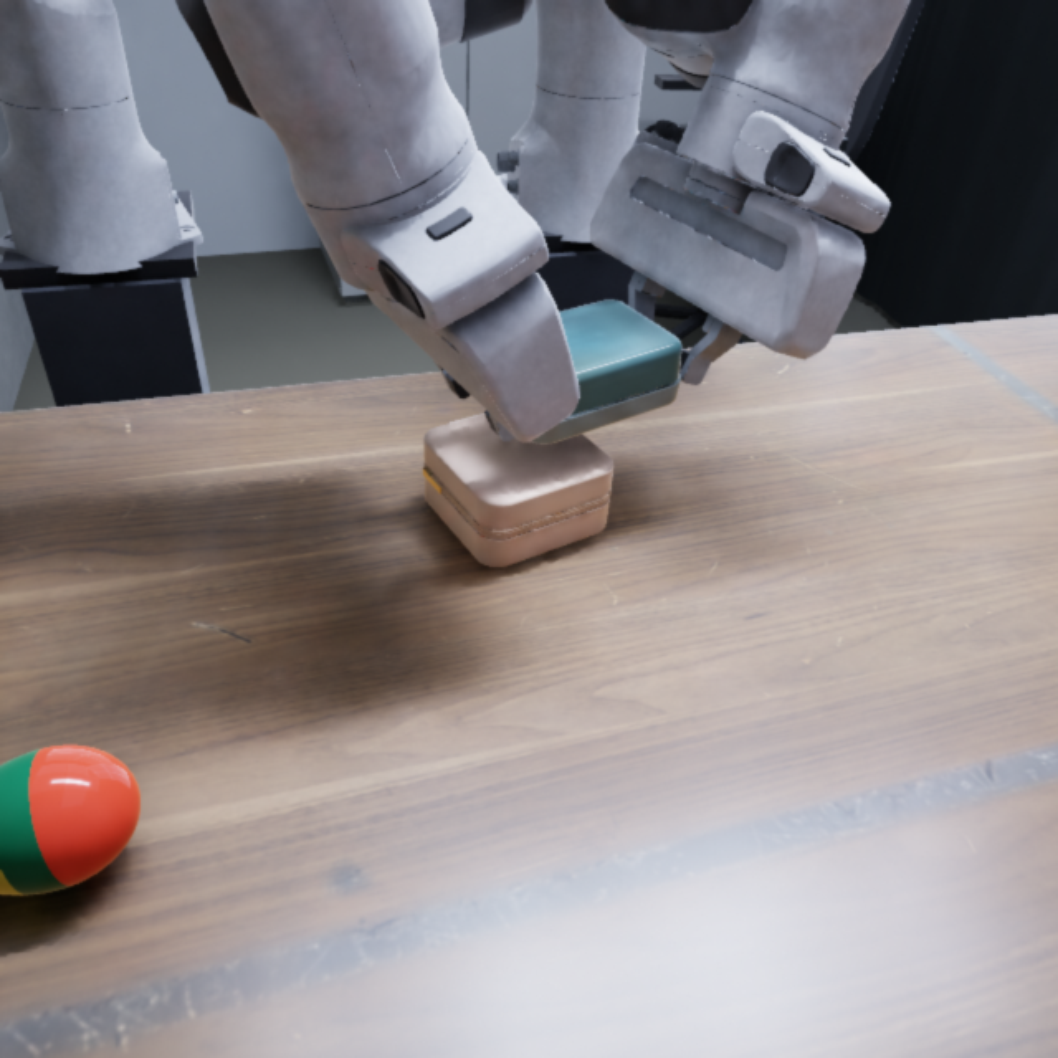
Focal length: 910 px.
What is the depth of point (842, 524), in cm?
61.4
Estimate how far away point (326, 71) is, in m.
0.359
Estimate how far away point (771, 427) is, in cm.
71.1
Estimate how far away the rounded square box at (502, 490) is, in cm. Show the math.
Physical size ≈ 12.2 cm
Opposite edges: (425, 490), (611, 490)
Size in pixels = 611 - 425 = 186 px
Depth = focal length * physical size / size in pixels = 910 * 12.2 / 186 = 59.7 cm
